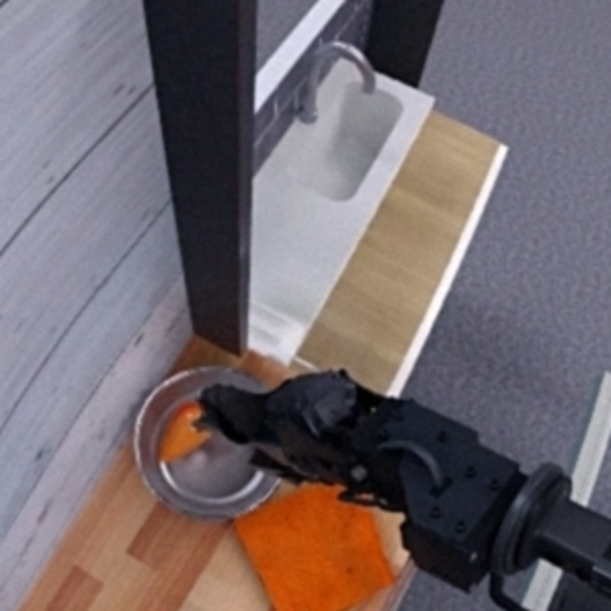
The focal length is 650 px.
Prompt: How far is the spot at (390,566) from the spot at (113,517) (inches)?
Response: 8.9

Prompt: How far is the spot at (489,486) from the spot at (536,370) (inches)?
Response: 42.3

Prompt: How far is the spot at (316,54) from the spot at (605,279) (inches)?
Response: 40.2

Prompt: What distance separates the spot at (390,566) from the camera (inches)?
Response: 19.3

Prompt: Is the spot at (605,279) in excess of 120 inches from the lens?
Response: No.

